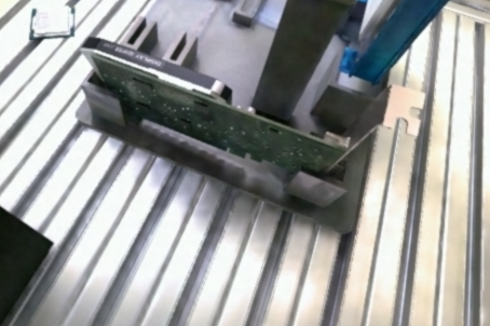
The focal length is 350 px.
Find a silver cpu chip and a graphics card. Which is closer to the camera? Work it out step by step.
Silver cpu chip: at (43, 23), depth: about 30.7 cm
Graphics card: at (145, 76), depth: about 19.1 cm
Depths: 19.1 < 30.7
Closer: graphics card
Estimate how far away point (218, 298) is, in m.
0.210
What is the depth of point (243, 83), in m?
0.283
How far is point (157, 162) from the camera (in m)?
0.253
